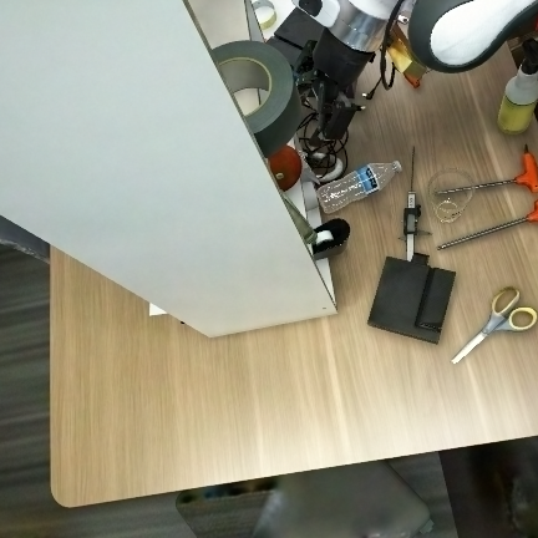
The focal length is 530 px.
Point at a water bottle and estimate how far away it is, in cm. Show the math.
Position in the image: (380, 172)
Endpoints: (320, 202), (396, 166)
Size in pixels = √((396 - 320)² + (202 - 166)²) = 84 px
Physical size ≈ 18.9 cm
Depth = focal length × physical size / size in pixels = 530 × 18.9 / 84 = 119.2 cm
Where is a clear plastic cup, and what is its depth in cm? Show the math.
Position in the image: (455, 192)
Endpoints: (443, 168), (460, 215)
Size in pixels = √((460 - 443)² + (215 - 168)²) = 50 px
Physical size ≈ 10.5 cm
Depth = focal length × physical size / size in pixels = 530 × 10.5 / 50 = 111.3 cm
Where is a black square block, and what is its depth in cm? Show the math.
Position in the image: (415, 314)
Endpoints: (378, 285), (448, 304)
Size in pixels = √((448 - 378)² + (304 - 285)²) = 73 px
Physical size ≈ 14.6 cm
Depth = focal length × physical size / size in pixels = 530 × 14.6 / 73 = 106.0 cm
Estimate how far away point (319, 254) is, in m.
1.14
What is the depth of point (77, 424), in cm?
118.1
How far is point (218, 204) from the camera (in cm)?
62.1
